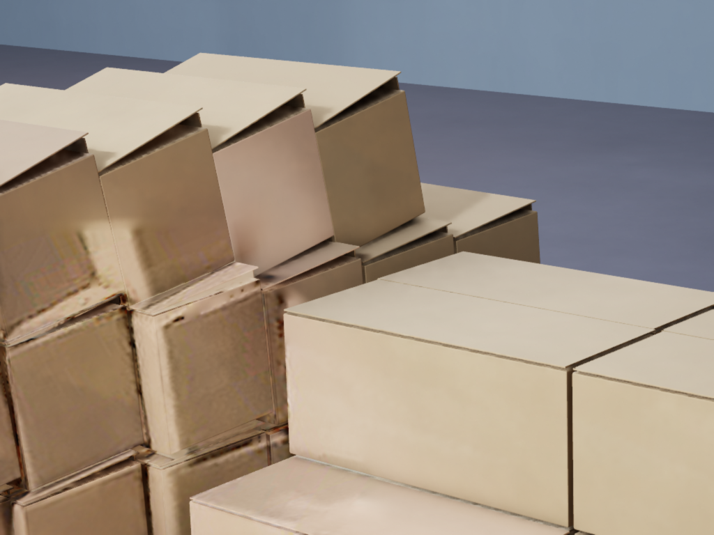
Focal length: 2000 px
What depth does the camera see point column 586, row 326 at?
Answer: approximately 46.3 in
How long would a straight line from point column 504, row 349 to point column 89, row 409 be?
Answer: approximately 10.5 in
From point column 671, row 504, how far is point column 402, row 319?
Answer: approximately 8.6 in
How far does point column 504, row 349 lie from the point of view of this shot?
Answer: approximately 44.7 in
